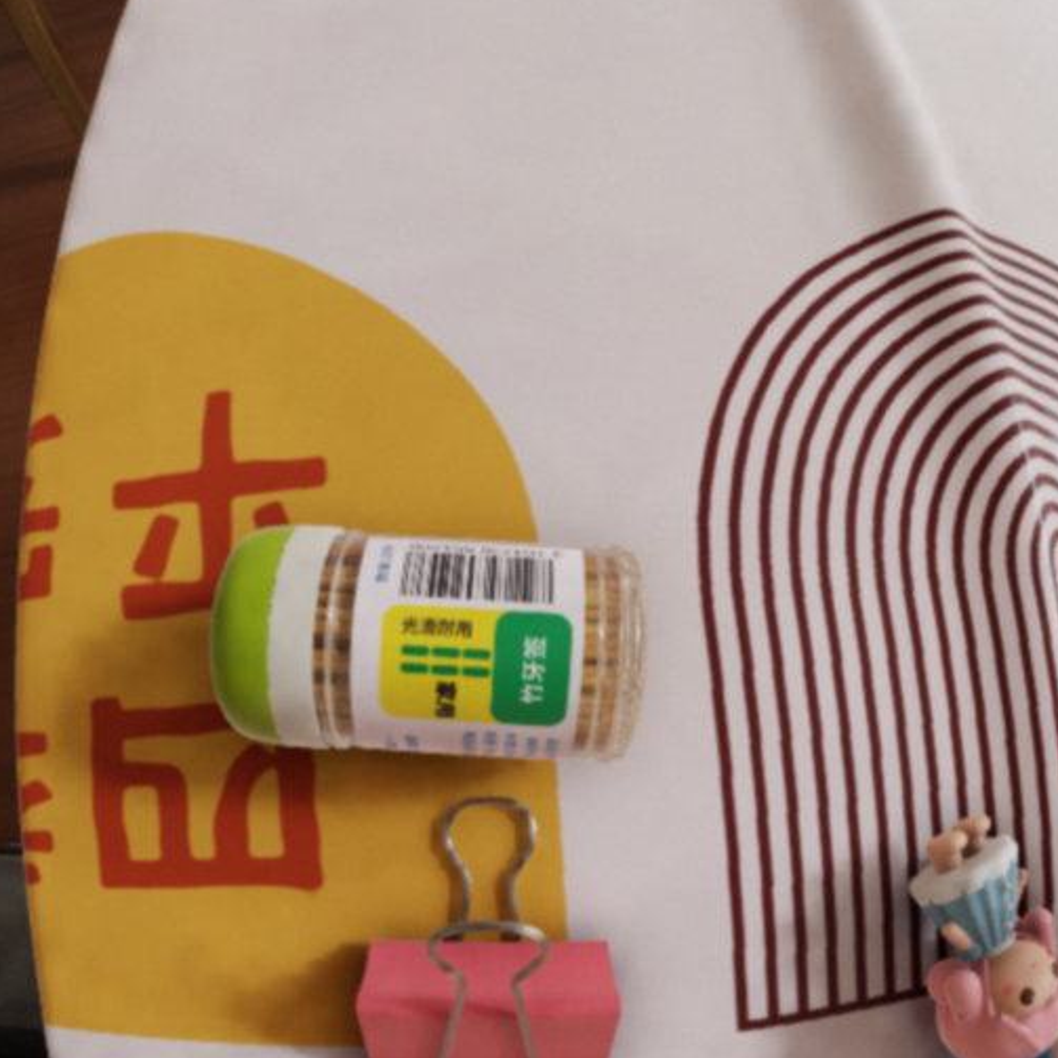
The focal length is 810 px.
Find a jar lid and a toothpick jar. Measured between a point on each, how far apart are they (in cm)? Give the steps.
Jar lid: pixel (278, 636), depth ≈ 13.3 cm
Toothpick jar: pixel (493, 672), depth ≈ 13.4 cm
Difference in the image plane ≈ 3.7 cm
Depth difference = 13.4 - 13.3 = 0.1 cm
Total distance = √(difference in the image plane² + depth difference²) = √(3.7² + 0.1²) = 3.7 cm
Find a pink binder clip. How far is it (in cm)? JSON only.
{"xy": [529, 1016], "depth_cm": 13.9}
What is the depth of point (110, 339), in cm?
19.0
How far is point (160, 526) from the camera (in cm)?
18.1
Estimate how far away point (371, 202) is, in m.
0.199
